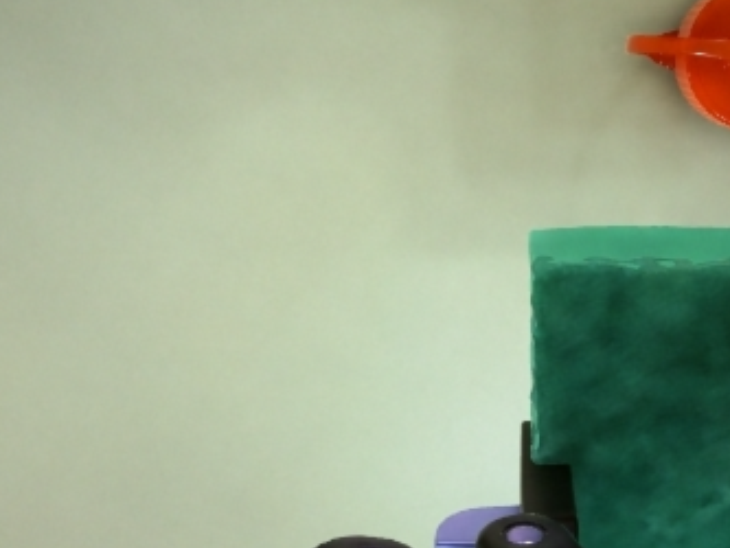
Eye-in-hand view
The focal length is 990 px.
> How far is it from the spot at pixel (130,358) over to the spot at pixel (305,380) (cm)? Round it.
5 centimetres
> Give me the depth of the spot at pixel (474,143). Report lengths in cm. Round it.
29 centimetres
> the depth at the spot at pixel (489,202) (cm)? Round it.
29 centimetres
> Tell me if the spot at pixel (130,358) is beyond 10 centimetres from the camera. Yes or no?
yes
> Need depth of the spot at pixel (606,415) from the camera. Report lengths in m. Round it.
0.14 metres
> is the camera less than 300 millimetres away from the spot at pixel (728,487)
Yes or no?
yes
